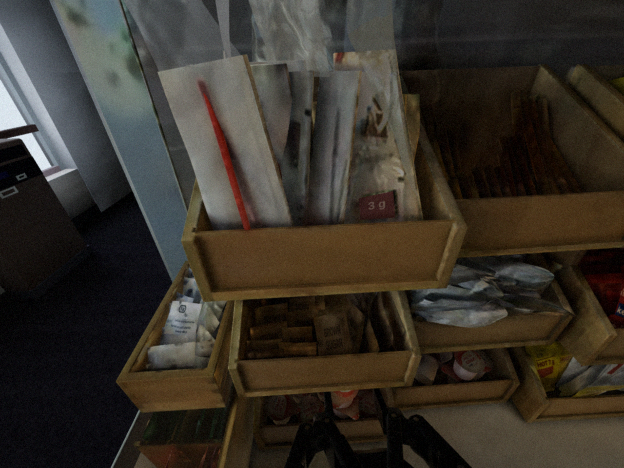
Question: From where this photo was taken, how far away is the brown paper sugar sachet at 335,322? Roughly is fine.
Answer: 24cm.

Question: how far the surface at 129,383 from the brown paper sugar sachet at 335,322
Roughly is fine.
Answer: 19cm.

Question: How much farther off is the surface at 45,355 than the long flat white packet at 203,68? Roughly is fine.
Answer: 128cm.

Question: What's the z-distance of the surface at 519,342 from the camera? Roughly is fine.
Answer: 27cm.

Question: What's the distance to the surface at 250,58 from the camera position? Roughly is fine.
Answer: 28cm.

Question: Depth order question: does the surface at 60,407 come after the surface at 129,383 going away from the camera?
Answer: Yes.

Question: How much more remote from the camera is the surface at 28,399 than the surface at 462,80? Roughly is fine.
Answer: 92cm.

